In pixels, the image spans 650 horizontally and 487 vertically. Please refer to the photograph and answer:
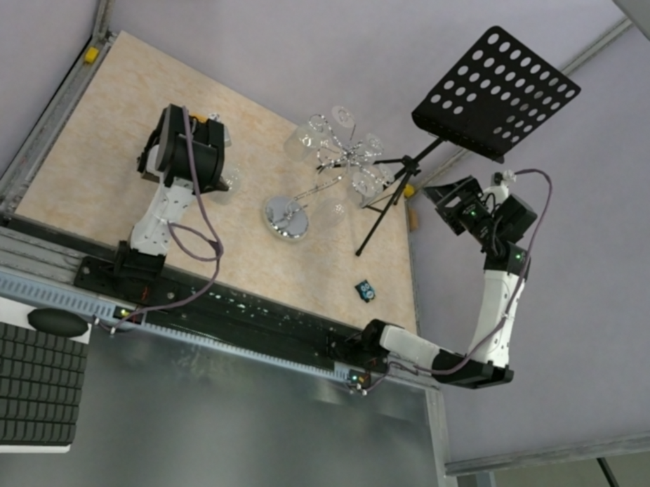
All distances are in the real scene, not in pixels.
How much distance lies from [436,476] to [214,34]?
1392 millimetres

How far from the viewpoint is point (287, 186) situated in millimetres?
1361

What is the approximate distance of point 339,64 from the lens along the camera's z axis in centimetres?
135.6

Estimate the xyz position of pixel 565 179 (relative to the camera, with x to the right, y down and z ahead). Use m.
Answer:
(0.667, -0.177, 1.207)

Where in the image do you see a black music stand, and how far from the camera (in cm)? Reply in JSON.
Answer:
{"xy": [461, 128], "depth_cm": 116.1}

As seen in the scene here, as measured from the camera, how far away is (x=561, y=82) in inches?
43.16

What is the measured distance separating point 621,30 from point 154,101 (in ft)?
4.317

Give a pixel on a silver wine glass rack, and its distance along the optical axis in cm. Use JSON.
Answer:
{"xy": [284, 208], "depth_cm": 127.3}

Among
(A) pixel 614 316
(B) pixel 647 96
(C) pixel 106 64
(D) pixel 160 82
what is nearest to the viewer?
(A) pixel 614 316

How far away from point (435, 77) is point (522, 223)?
0.715 m

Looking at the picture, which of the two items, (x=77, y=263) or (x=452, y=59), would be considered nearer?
(x=77, y=263)

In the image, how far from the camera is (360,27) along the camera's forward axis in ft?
4.128

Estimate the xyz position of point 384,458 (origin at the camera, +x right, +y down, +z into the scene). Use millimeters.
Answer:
(147, 535, 1079)

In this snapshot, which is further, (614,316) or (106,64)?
(106,64)

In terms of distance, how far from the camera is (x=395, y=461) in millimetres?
1095

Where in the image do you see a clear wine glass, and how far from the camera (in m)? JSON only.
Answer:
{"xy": [292, 146], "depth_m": 1.052}

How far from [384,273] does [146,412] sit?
2.736ft

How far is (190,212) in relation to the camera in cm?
111.0

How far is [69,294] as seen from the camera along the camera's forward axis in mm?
852

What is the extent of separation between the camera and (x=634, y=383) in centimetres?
89.3
